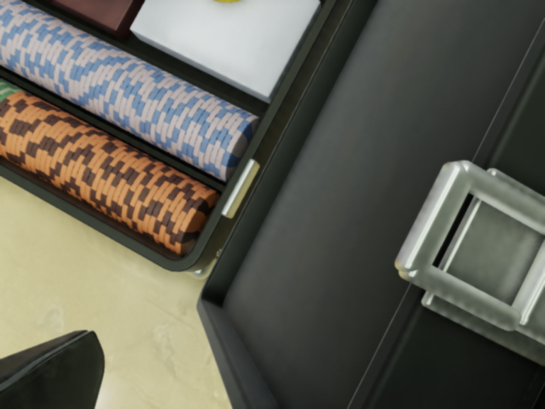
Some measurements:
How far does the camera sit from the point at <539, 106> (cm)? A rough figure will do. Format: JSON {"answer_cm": 9}
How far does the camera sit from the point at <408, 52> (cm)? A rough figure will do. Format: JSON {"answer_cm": 21}
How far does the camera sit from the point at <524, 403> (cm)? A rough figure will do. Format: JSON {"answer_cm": 10}
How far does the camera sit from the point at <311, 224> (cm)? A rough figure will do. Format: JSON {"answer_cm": 21}
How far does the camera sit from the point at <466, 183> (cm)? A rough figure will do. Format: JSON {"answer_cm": 9}
